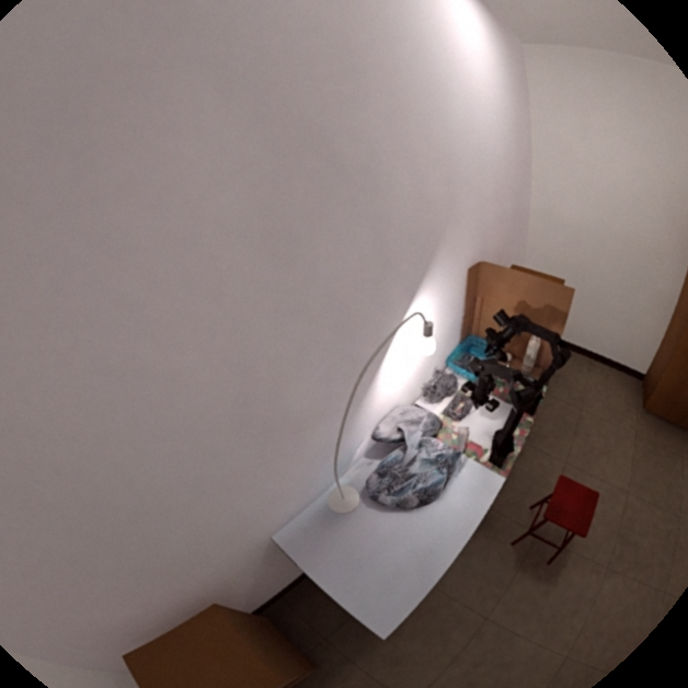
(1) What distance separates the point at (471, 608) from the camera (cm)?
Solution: 111.7 centimetres.
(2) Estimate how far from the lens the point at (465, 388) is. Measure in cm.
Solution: 127.3 centimetres.
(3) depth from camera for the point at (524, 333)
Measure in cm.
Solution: 146.6 centimetres.
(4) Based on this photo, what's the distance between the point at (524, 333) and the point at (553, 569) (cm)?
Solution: 141.2 centimetres.
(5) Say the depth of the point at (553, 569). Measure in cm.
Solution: 116.0 centimetres.
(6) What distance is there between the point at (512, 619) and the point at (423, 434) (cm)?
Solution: 126.9 centimetres.
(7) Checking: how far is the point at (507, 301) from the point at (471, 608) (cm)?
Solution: 165.8 centimetres.
